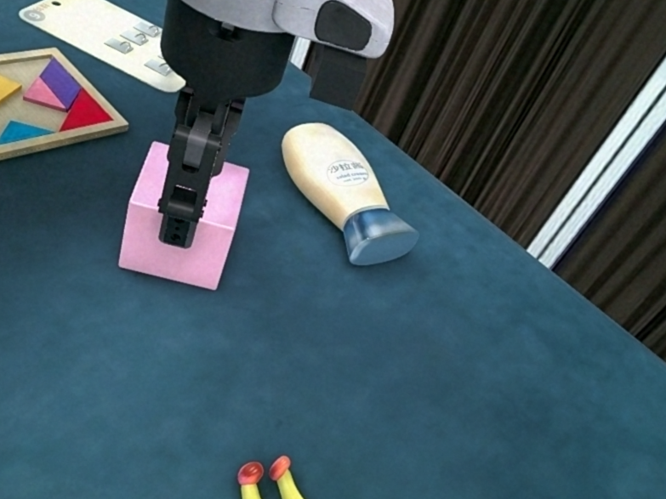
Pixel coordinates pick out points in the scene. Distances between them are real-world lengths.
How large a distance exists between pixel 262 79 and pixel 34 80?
12.23 inches

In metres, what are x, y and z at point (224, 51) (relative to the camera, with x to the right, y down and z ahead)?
(-0.059, -0.108, 0.376)

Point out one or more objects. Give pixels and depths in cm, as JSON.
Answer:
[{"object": "cream bottle", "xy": [329, 185], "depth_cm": 58.9}, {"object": "cream card", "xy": [141, 53], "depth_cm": 69.7}]

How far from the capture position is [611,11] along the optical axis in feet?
2.85

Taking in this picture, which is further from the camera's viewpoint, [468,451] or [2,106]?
[2,106]

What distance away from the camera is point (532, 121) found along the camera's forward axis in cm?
99.5

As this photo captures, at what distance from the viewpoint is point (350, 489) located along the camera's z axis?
435 millimetres

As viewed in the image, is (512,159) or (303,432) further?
(512,159)

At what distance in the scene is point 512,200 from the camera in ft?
3.52

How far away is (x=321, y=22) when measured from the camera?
1.194 ft

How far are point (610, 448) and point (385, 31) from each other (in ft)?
1.22

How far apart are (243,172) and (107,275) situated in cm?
12.2

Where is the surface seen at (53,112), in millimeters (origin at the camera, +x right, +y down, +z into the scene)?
(-236, -116, 589)

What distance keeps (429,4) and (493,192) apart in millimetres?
306

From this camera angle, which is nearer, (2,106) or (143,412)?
(143,412)

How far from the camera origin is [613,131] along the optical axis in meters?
0.93

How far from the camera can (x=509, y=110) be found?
1.01m

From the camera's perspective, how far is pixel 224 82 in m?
0.39
